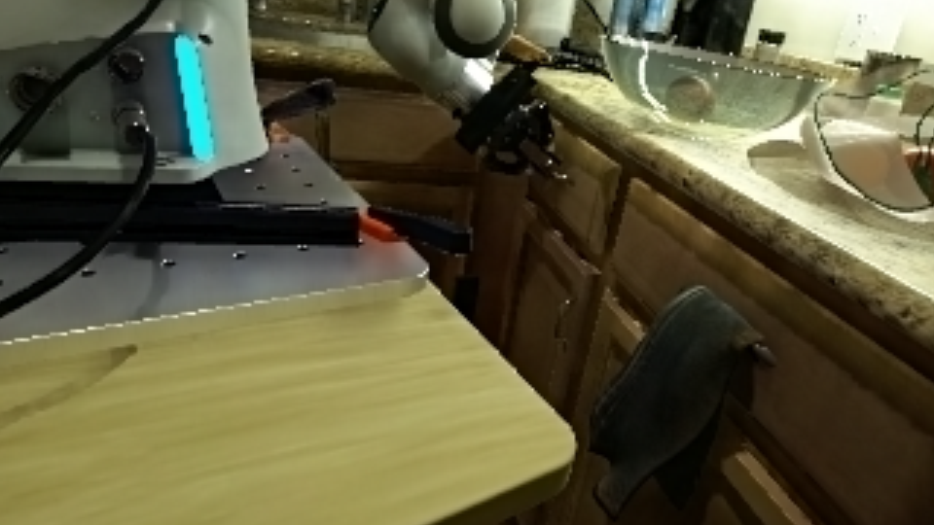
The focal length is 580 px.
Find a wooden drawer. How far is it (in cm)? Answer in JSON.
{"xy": [570, 193], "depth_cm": 91.4}
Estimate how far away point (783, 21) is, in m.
1.344
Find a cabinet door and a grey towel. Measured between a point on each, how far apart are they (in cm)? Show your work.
Cabinet door: at (535, 296), depth ≈ 107.7 cm
Grey towel: at (684, 371), depth ≈ 53.9 cm
Gap across the image ≈ 12.3 cm
Depth gap = 107.7 - 53.9 = 53.8 cm
Distance = sqrt(gap across the image^2 + depth gap^2) = sqrt(12.3^2 + 53.8^2) = 55.2 cm
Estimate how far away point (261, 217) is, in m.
0.371
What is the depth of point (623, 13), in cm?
154.3
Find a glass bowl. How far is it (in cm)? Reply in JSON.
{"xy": [722, 80], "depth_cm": 62.9}
